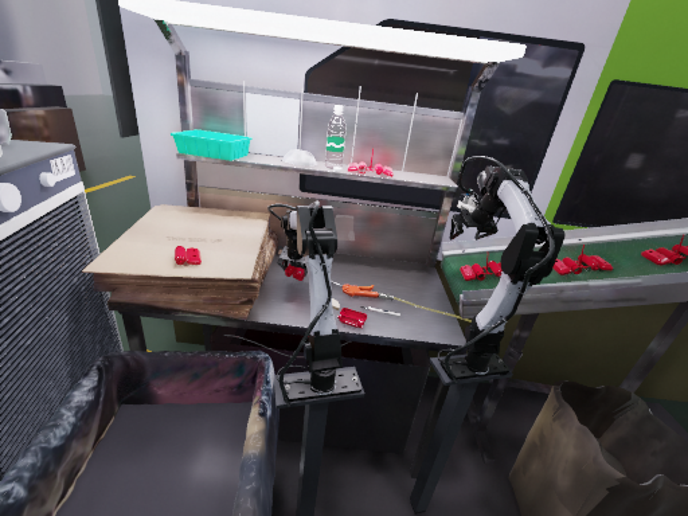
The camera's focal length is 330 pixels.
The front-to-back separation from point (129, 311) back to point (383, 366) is 0.227 m.
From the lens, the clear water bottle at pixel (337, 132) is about 1.231 m away.
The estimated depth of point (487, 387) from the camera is 1.935 m.
